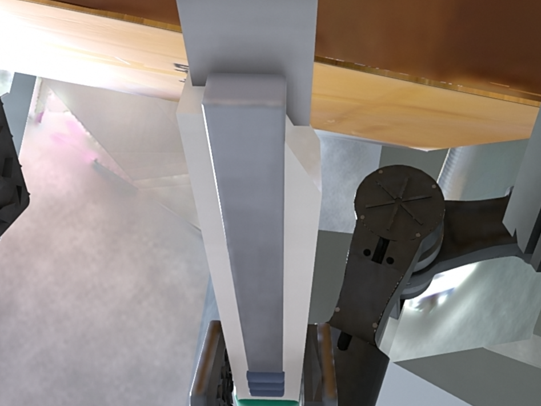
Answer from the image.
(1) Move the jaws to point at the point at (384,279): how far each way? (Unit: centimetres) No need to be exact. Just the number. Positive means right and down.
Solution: (7, 21)
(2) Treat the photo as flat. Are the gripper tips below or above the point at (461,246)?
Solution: above
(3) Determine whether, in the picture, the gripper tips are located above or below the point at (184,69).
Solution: below
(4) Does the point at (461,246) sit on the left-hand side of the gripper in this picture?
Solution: no
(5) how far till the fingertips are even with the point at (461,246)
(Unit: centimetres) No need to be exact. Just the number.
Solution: 25
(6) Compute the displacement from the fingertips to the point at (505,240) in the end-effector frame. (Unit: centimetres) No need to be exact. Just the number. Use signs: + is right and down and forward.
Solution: (19, 22, 25)
